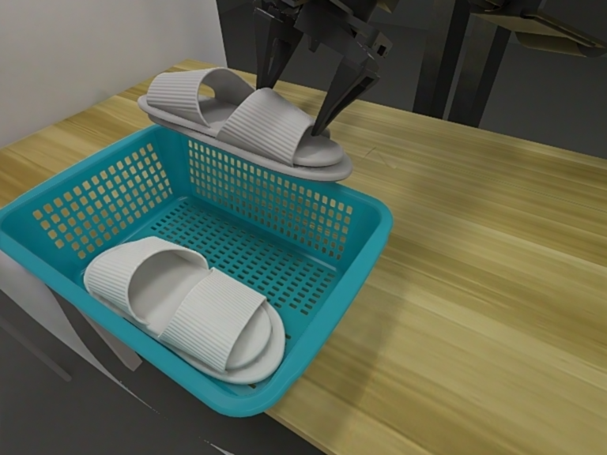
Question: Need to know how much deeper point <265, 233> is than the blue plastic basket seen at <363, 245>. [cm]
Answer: 8.7 centimetres

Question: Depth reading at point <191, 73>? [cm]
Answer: 37.7 centimetres

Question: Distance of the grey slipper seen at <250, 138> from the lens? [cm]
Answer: 34.0 centimetres

